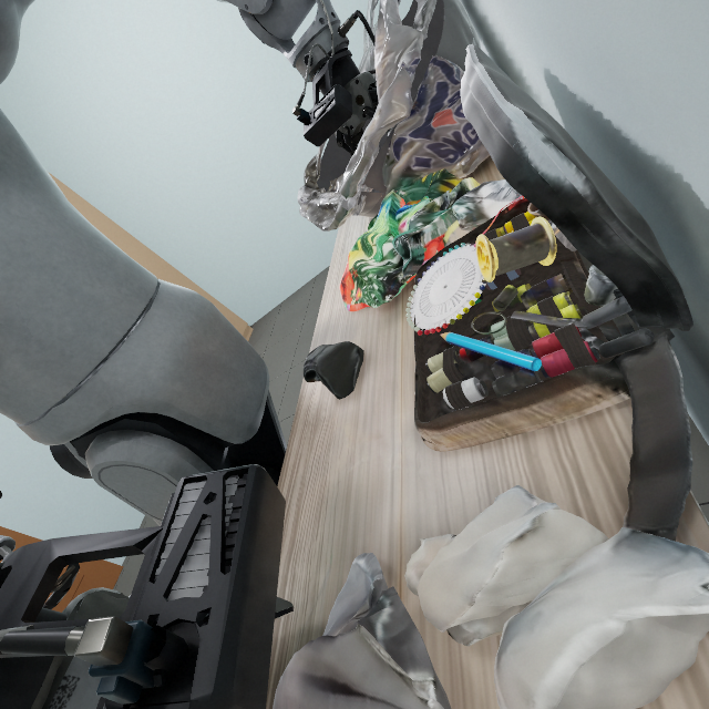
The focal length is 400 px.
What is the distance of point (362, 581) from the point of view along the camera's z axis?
0.751 feet

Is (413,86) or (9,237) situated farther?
(413,86)

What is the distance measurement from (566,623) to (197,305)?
46.6 centimetres

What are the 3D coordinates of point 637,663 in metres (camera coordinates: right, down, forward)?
(0.096, 0.105, 0.135)

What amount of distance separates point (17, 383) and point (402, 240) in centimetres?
38.5

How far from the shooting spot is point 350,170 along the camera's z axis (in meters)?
0.48

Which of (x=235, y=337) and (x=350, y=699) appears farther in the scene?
(x=235, y=337)

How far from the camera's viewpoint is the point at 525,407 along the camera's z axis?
0.735 feet

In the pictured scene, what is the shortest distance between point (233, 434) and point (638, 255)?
44.1 cm

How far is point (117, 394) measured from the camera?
0.40 metres

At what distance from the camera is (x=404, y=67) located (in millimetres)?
427

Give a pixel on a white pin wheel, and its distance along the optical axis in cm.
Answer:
[464,286], 30.4 cm

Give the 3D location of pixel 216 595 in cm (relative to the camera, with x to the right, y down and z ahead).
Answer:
(-3.7, 6.4, 10.6)

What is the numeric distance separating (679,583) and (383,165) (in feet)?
1.55

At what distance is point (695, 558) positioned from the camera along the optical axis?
0.446 feet

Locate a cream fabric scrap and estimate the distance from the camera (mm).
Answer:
[592,598], 141 mm

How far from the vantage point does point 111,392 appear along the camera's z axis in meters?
0.40

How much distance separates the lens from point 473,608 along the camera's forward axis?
16.1 centimetres

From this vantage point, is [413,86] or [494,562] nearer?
[494,562]

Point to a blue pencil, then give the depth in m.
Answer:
(500,355), 0.241 m
